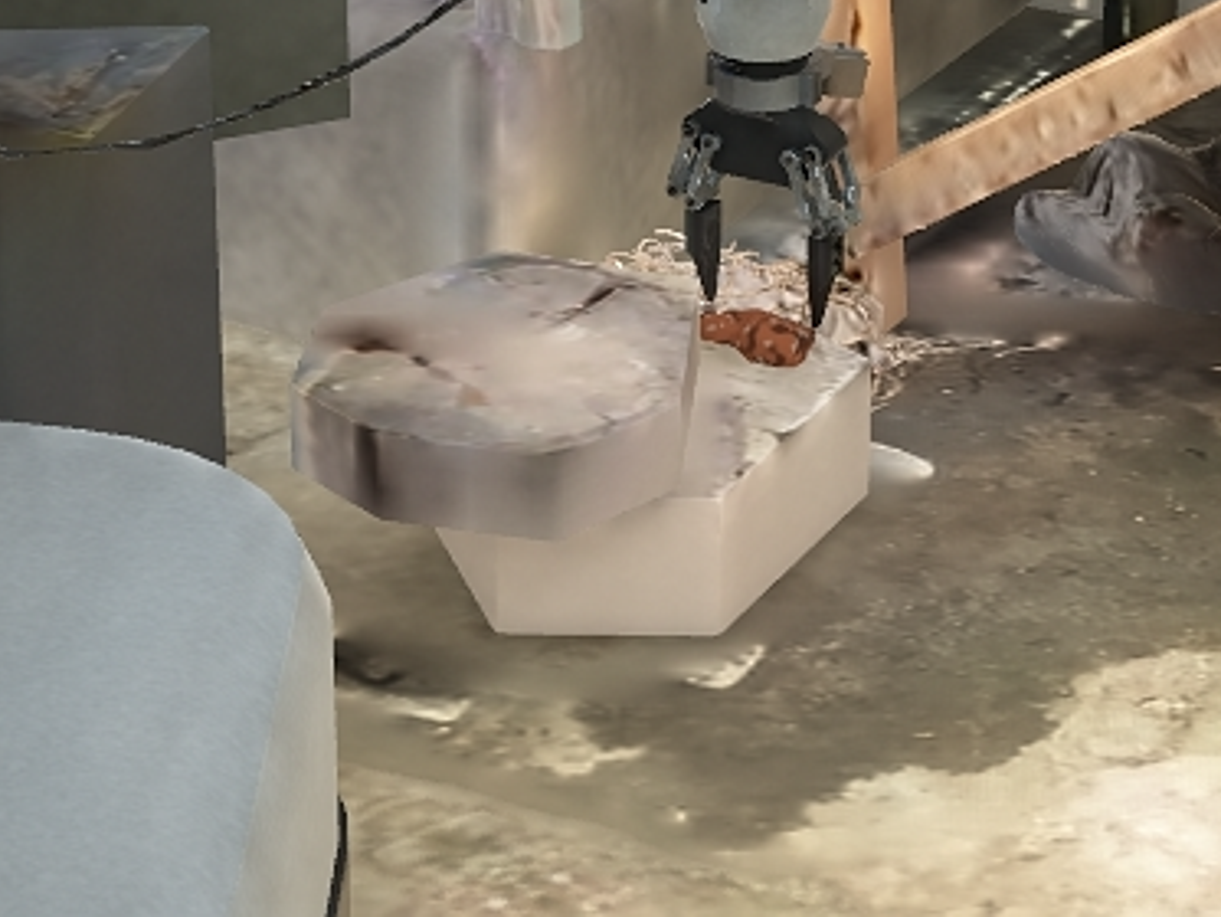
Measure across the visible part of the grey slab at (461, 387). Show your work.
Actual size ≈ 21.9 cm
Edges: (298, 364), (690, 420)
Size in pixels = √((690 − 298)² + (420 − 364)²) = 396 px
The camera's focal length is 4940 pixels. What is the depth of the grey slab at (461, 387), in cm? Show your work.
Distance from the camera = focal length × actual size ÷ size in pixels = 4940 × 21.9 ÷ 396 = 273.2 cm
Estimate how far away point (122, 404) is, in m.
2.521
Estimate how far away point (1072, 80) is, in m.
2.899
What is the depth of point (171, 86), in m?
2.533
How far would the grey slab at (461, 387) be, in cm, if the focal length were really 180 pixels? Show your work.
Distance from the camera = focal length × actual size ÷ size in pixels = 180 × 21.9 ÷ 396 = 10.0 cm
